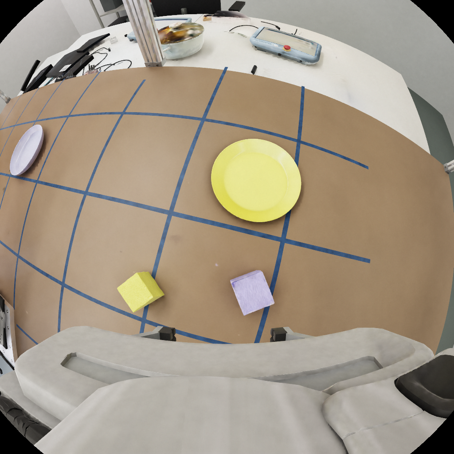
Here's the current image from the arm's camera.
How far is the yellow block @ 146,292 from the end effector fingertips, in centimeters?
21.9
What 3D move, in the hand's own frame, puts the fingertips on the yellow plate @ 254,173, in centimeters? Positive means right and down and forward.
[6.2, -24.0, 23.4]
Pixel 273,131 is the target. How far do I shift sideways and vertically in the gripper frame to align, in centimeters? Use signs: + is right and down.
[11.6, -35.7]
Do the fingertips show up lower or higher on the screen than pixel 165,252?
lower
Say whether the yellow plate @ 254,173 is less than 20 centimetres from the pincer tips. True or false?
false
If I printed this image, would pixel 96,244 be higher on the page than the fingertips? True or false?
true
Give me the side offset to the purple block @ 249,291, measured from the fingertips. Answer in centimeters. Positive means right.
4.0
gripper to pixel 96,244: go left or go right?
left
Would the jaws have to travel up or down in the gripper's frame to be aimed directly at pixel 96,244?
up
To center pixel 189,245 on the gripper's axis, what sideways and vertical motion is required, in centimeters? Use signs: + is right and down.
[-7.1, -8.7]
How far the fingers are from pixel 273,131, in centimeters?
44.6
